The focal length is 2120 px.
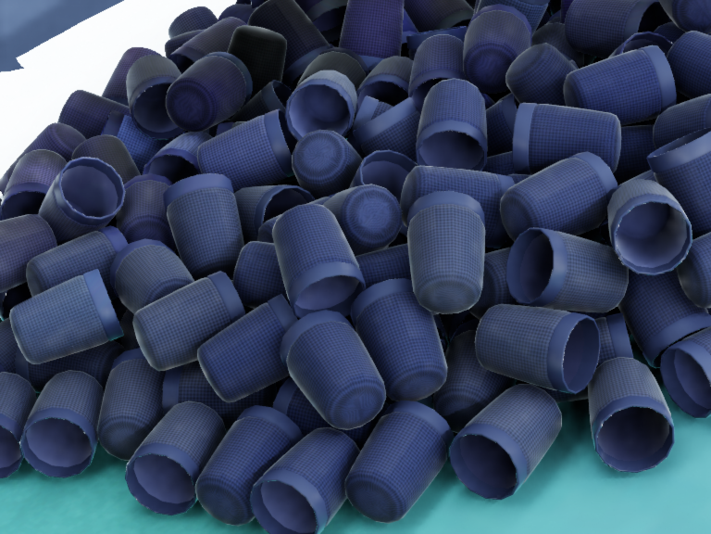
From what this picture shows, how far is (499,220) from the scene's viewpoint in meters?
1.01

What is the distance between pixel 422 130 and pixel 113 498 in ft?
0.78

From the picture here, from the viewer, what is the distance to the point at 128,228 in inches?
42.70

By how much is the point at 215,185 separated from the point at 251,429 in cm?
15.8

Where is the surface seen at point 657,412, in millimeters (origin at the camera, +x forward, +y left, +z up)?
(924, -132, -63)

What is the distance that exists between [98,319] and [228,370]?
0.09 metres

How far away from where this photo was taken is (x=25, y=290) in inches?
45.15

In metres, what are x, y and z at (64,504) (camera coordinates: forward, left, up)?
(1.004, 0.138, -0.113)

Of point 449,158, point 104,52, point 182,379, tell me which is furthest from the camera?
point 104,52

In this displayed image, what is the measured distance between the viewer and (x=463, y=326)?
3.293 feet

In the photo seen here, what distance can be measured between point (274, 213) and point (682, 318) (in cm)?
24.7

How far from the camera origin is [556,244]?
0.95 meters

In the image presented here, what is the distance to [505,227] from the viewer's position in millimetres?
997

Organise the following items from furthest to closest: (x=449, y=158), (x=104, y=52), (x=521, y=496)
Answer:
(x=104, y=52), (x=449, y=158), (x=521, y=496)

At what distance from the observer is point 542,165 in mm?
1029

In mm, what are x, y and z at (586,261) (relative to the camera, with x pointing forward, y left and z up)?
(960, -105, 2)

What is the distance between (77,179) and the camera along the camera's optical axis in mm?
1106

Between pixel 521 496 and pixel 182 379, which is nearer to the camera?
pixel 521 496

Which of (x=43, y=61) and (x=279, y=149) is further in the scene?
(x=43, y=61)

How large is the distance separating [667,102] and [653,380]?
0.17m

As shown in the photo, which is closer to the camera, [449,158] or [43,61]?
[449,158]

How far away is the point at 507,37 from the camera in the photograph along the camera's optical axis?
111.6 cm

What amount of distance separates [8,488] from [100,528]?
0.217 ft
